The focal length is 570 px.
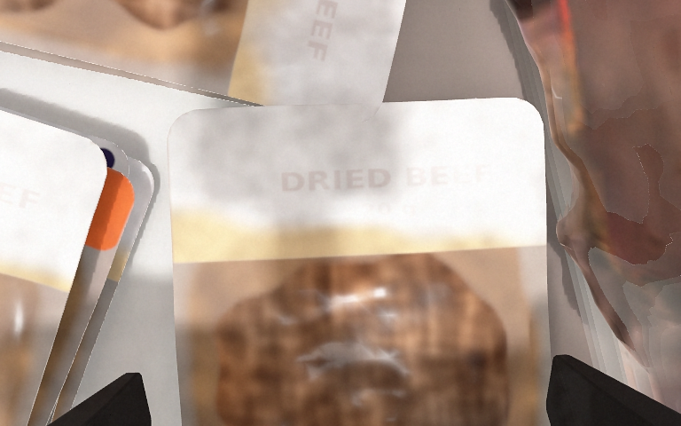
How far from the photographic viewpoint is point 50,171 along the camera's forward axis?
0.389 feet

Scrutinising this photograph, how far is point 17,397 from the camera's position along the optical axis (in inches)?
4.67

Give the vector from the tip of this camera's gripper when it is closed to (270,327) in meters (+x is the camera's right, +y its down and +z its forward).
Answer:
(-0.016, -0.012, 0.002)

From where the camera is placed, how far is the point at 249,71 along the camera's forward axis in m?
0.119

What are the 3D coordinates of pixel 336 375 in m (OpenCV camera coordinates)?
(-0.001, 0.034, 0.119)

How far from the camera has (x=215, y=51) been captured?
119 mm

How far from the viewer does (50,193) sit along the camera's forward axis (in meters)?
0.119

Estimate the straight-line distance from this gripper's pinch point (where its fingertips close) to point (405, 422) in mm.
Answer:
15

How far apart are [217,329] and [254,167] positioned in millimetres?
35

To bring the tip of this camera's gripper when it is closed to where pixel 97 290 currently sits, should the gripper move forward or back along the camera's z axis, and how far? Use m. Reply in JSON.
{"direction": "forward", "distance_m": 0.020}

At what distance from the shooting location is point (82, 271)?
5.31 inches

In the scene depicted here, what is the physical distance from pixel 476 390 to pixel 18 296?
3.84 inches

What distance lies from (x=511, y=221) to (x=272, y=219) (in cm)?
5.1

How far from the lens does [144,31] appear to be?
0.385 feet

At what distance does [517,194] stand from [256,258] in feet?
0.187

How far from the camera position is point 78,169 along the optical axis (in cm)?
11.9

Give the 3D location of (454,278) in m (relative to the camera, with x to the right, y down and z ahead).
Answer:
(0.024, 0.014, 0.119)

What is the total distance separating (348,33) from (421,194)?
0.122 feet

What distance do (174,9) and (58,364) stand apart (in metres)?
0.086

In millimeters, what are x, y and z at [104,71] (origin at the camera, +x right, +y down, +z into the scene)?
(-55, -33, 133)

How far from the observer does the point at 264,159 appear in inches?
4.74

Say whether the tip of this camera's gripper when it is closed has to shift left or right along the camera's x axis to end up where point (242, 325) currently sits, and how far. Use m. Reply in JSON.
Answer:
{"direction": "left", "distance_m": 0.022}
